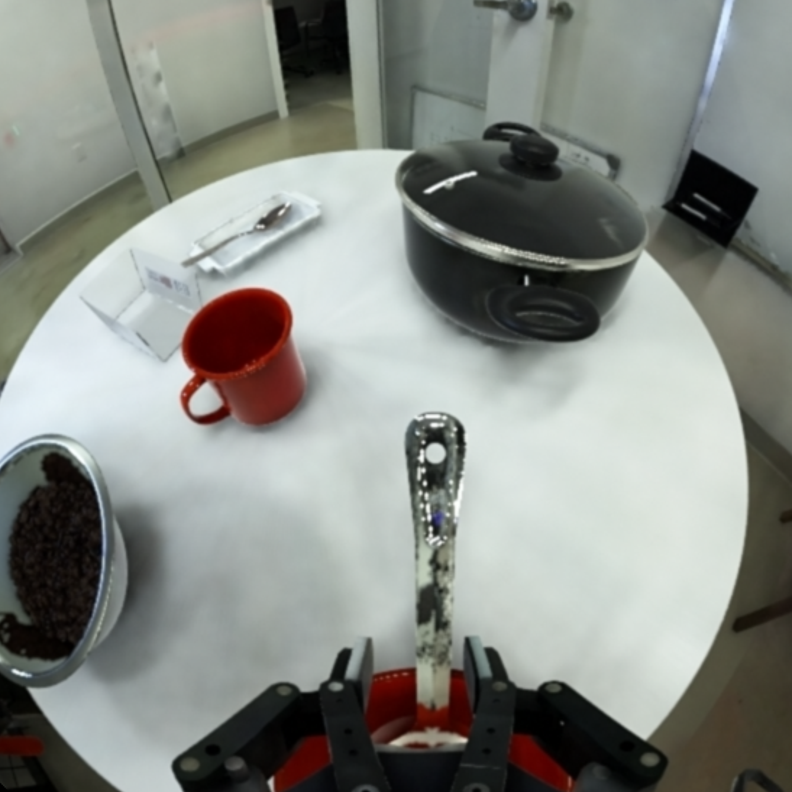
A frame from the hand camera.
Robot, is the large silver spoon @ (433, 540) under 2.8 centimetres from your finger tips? no
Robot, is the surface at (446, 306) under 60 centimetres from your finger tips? yes
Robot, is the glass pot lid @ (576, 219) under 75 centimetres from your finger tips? yes
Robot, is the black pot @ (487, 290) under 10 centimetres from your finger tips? no
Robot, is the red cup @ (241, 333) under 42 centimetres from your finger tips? yes
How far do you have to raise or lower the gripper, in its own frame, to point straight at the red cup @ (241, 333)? 18.1 centimetres up
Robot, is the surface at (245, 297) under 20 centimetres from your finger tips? no
